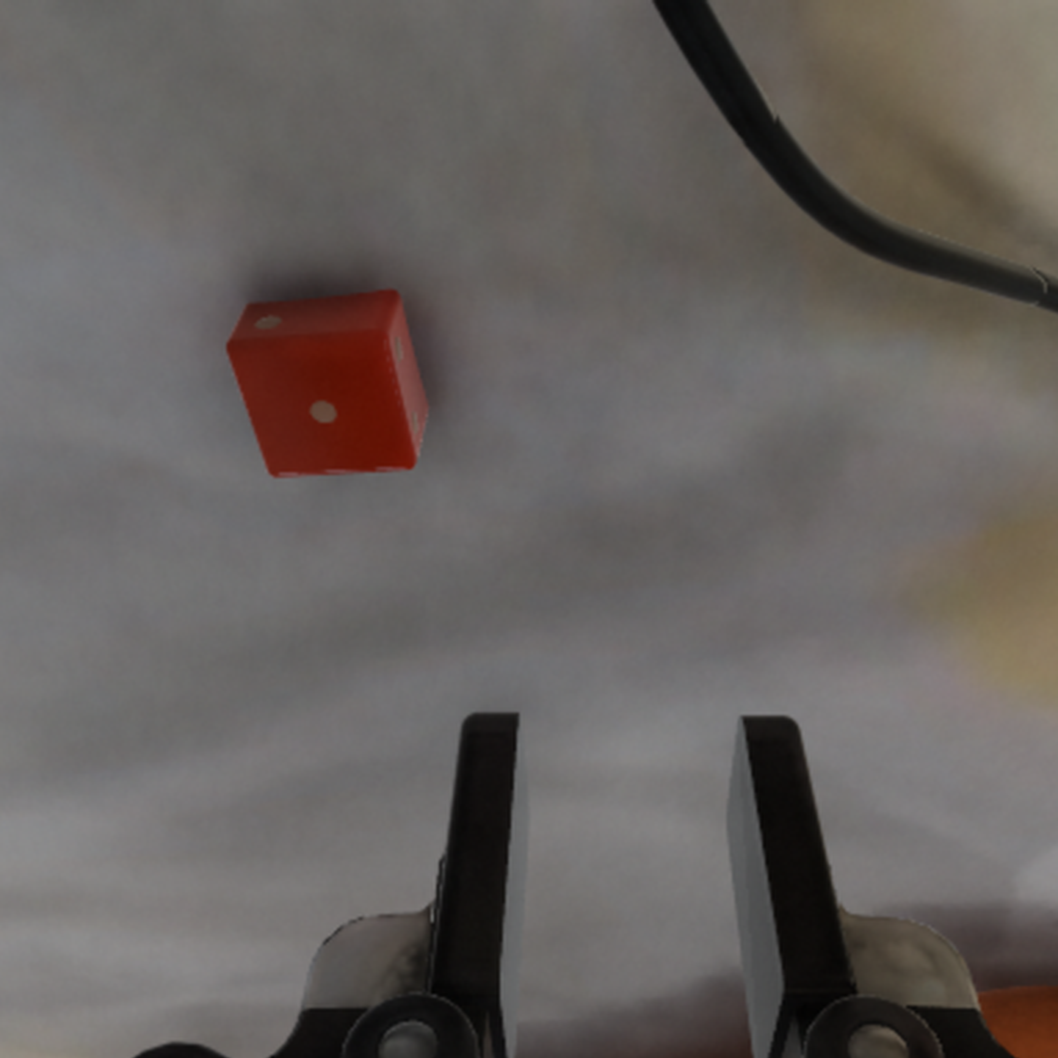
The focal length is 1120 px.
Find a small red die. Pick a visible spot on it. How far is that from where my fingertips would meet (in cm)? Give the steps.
Where the fingertips would meet: pixel (628, 764), depth ≈ 13.9 cm
Small red die: pixel (332, 415), depth ≈ 11.3 cm
Ahead = object depth − fingertip depth = 11.3 − 13.9 = -2.6 cm
Right of the fingertips ≈ -3.0 cm
Down from the fingertips ≈ -3.7 cm
Straight-line distance = √(ahead² + right² + down²) = √((-2.6)² + (-3.0)² + (-3.7)²) = 5.4 cm
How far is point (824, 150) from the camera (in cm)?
12.0
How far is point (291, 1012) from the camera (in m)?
0.237
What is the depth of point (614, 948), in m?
0.221
